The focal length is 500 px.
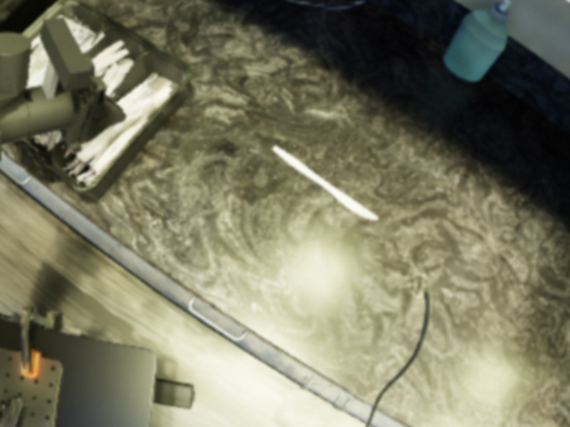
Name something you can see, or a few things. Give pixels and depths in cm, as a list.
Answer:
- soap bottle (491,41): 71.4 cm
- white plastic utensil (305,170): 73.9 cm

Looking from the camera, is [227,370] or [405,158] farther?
[227,370]

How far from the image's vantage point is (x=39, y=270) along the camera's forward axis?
4.685ft

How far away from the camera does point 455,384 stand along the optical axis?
2.152 feet

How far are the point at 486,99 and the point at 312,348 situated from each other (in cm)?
53.4

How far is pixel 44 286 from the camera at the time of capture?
4.636 ft

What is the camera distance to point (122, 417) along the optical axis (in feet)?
2.172

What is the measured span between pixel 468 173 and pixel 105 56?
61.3 cm

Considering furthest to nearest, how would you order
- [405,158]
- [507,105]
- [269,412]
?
[269,412]
[507,105]
[405,158]

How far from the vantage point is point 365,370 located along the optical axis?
2.146 ft

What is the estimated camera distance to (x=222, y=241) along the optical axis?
27.46 inches

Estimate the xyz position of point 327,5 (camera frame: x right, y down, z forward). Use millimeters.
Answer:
(71, -385, 857)

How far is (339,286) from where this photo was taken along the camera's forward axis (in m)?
0.690

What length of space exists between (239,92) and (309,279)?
320mm

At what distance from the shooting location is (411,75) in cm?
82.1

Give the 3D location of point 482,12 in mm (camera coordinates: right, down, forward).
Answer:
(304, -325, 699)

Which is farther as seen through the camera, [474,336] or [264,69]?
[264,69]

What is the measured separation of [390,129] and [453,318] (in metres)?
0.316
